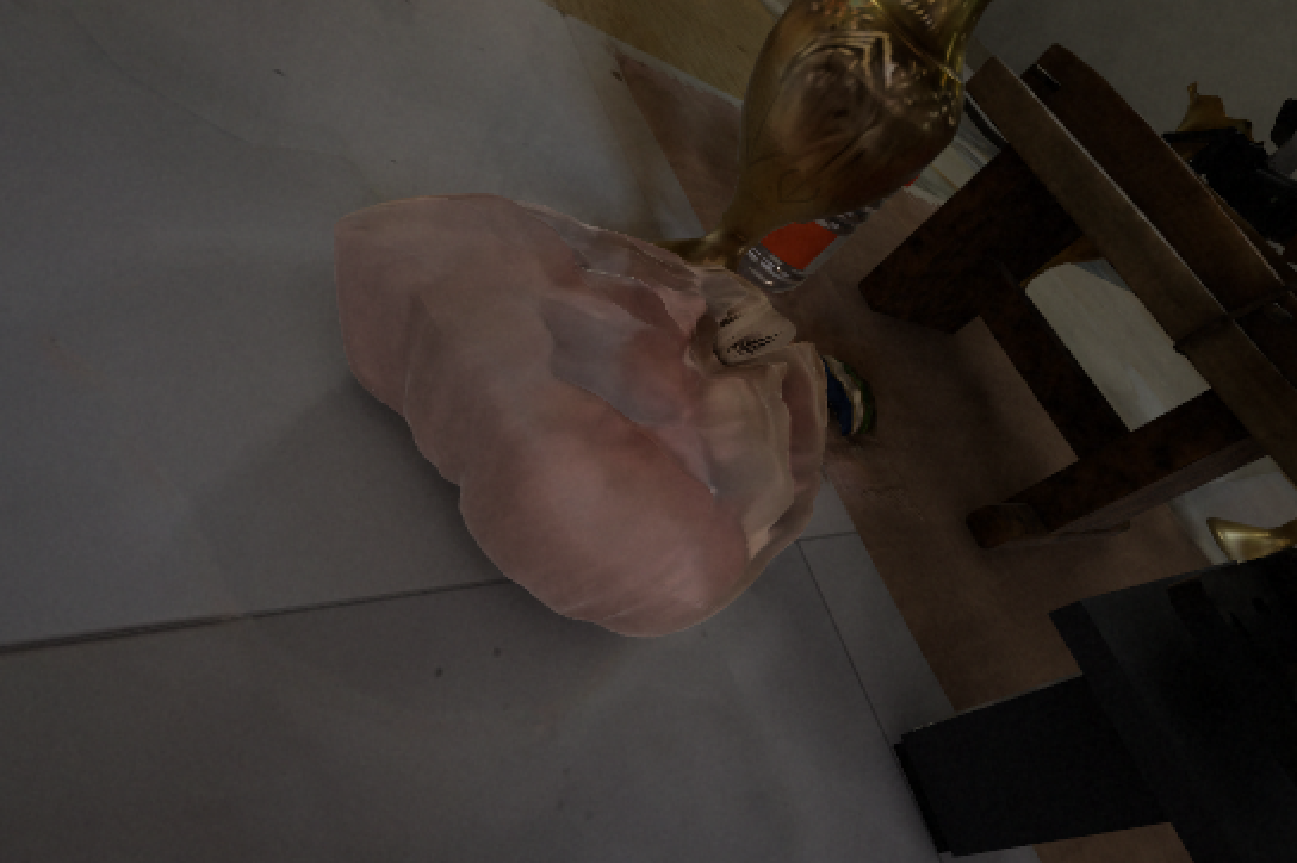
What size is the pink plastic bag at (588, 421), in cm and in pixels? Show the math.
Actual span ≈ 19.2 cm
Endpoints: (343, 339), (815, 498)
Span in the image = √((815 - 343)² + (498 - 339)²) = 498 px
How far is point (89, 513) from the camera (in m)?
0.21
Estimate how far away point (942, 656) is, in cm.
41.4
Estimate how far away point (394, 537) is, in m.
0.26
